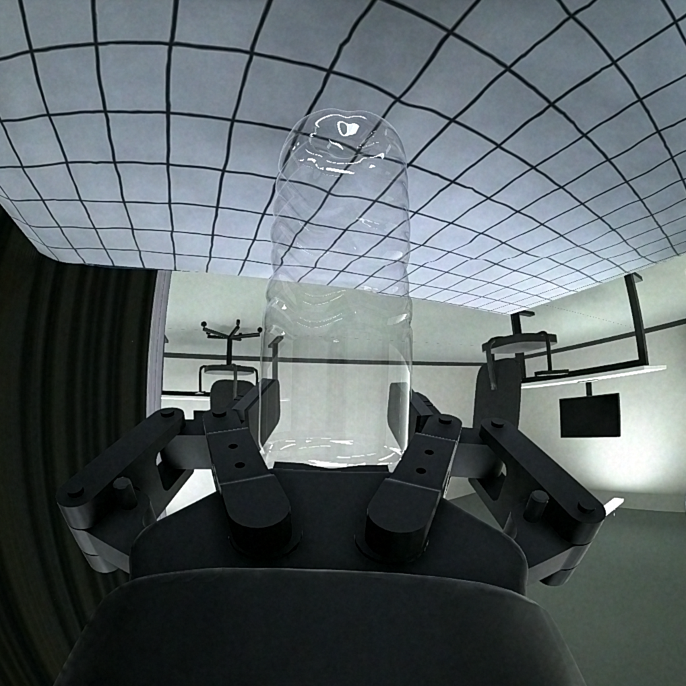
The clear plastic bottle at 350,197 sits 11.4 cm from the camera.
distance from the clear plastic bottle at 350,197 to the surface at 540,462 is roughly 10.8 cm
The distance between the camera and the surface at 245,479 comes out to 6.7 cm.
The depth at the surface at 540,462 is 8.1 cm.
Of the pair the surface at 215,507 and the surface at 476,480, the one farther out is the surface at 476,480.
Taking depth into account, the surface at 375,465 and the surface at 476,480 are 4.5 cm apart.
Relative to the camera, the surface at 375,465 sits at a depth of 8.7 cm.
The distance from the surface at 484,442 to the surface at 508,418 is 197.6 cm.
